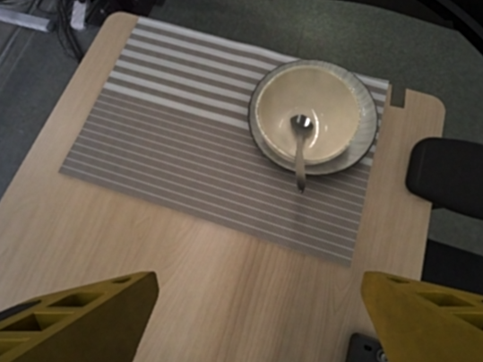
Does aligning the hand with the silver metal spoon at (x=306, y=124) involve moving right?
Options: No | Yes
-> Yes
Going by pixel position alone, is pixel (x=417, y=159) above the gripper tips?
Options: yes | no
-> yes
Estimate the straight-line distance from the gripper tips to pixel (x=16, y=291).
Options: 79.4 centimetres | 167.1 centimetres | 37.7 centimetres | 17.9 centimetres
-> 37.7 centimetres
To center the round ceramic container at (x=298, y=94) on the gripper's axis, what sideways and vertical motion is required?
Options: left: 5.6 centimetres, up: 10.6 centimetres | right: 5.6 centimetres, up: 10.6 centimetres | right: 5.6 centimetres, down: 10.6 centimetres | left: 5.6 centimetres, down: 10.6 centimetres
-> right: 5.6 centimetres, up: 10.6 centimetres
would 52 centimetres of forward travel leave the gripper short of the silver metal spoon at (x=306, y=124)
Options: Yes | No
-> No
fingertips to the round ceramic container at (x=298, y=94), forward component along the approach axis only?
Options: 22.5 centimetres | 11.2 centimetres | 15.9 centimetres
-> 22.5 centimetres
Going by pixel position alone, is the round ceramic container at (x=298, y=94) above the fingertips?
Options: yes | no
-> yes
